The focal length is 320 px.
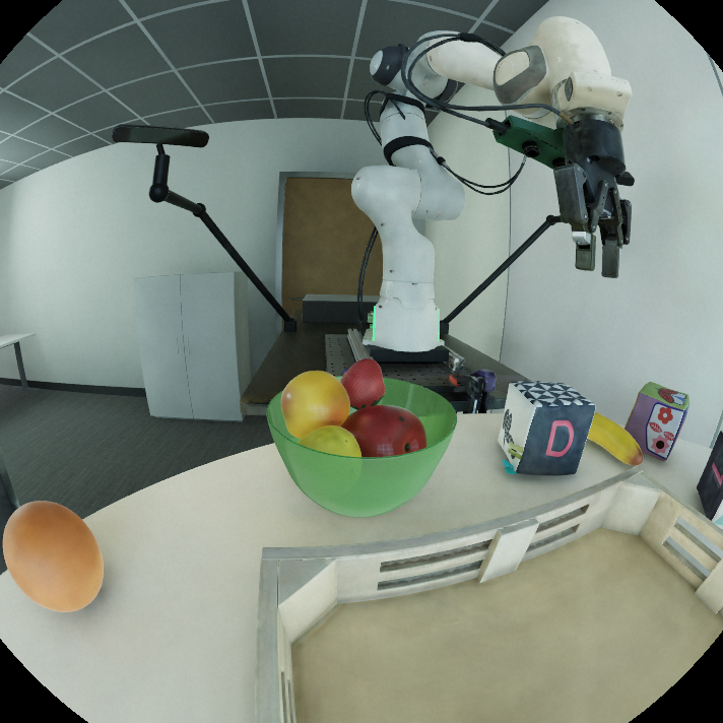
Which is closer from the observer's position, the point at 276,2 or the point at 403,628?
the point at 403,628

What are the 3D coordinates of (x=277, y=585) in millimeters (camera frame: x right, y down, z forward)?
(-39, 106, 120)

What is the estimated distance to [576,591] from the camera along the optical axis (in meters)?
0.141

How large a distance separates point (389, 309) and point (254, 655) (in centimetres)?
59.9

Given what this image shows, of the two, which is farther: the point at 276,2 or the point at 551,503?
the point at 276,2

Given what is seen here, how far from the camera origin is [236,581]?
0.543 ft

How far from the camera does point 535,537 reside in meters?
0.170

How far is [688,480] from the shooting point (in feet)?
0.717

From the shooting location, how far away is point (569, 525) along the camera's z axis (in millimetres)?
177

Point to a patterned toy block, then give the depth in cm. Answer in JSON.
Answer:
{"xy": [535, 412], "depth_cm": 26.5}

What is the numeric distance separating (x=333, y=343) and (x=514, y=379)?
47.3 centimetres

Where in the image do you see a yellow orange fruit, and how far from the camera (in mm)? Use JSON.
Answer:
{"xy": [309, 392], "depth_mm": 247}

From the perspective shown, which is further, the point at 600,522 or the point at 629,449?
the point at 629,449

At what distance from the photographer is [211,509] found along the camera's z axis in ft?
0.757

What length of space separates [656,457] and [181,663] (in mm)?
517

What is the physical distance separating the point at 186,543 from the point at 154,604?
0.061 m

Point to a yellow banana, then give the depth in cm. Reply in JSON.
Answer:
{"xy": [615, 435], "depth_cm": 29.7}

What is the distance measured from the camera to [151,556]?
0.166 metres

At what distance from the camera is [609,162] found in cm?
21.1

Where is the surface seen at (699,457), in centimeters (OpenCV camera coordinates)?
(48.8, 14.5, 25.3)
